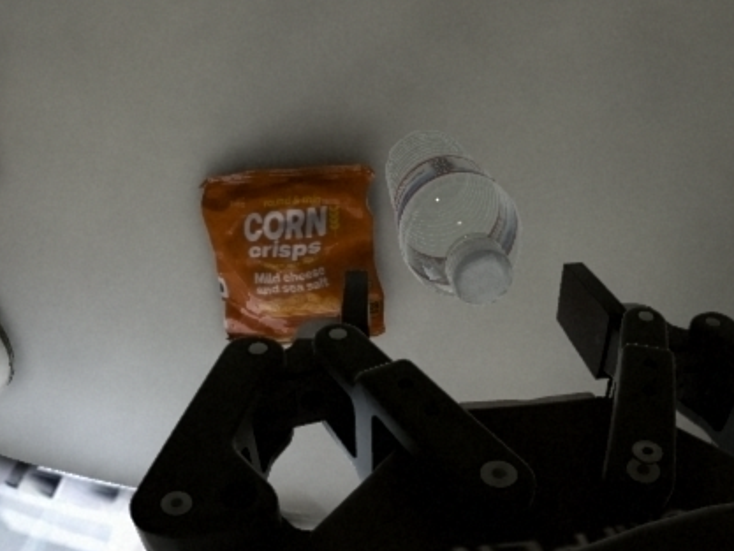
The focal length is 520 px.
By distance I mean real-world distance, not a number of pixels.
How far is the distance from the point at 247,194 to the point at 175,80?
0.352 ft

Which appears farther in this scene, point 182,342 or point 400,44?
point 182,342

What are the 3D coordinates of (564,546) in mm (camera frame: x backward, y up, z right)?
(-66, -40, 29)

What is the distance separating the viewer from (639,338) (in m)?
0.11

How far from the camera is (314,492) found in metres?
0.55

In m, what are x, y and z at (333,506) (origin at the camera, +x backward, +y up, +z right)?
(-0.565, -0.268, -0.038)

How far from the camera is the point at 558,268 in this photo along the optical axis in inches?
17.31

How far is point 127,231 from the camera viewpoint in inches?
16.33

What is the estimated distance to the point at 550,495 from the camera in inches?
2.98

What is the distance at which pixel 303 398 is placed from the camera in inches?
4.55

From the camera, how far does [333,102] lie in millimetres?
375

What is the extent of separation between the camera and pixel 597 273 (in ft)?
1.46

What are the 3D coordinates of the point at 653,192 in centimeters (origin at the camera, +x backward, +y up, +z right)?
(-41.1, 6.9, 25.5)

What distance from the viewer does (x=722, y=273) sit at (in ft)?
1.48

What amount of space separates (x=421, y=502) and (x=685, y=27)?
446 millimetres

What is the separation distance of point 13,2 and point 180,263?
0.27 m

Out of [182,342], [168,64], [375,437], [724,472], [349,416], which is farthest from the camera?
[182,342]

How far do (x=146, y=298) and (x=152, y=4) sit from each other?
0.25m

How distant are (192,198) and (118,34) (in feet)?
0.48

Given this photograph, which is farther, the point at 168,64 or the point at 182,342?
the point at 182,342

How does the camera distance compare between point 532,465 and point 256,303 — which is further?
point 256,303

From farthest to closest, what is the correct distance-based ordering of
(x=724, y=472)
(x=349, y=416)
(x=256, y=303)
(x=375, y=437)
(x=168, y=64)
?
(x=256, y=303), (x=168, y=64), (x=349, y=416), (x=375, y=437), (x=724, y=472)

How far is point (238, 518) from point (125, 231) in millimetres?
398
